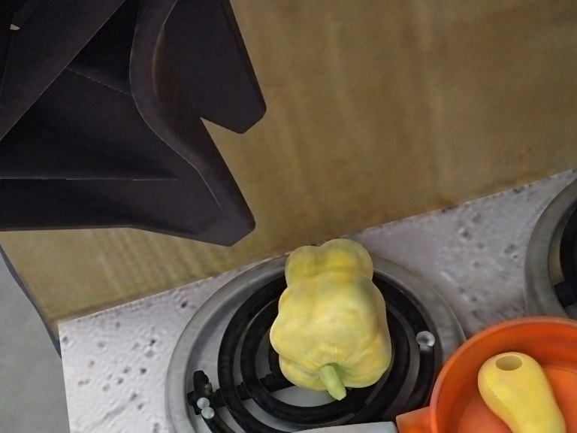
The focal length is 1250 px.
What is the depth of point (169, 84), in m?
0.243
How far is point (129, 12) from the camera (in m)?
0.226
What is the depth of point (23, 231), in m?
0.545
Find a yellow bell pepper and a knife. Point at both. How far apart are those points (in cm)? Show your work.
Yellow bell pepper: at (316, 330), depth: about 48.3 cm
Knife: at (523, 407), depth: about 47.8 cm
Gap in the image plane: about 8.4 cm
Depth gap = 48.3 - 47.8 = 0.5 cm
Total distance = sqrt(gap in the image plane^2 + depth gap^2) = sqrt(8.4^2 + 0.5^2) = 8.4 cm
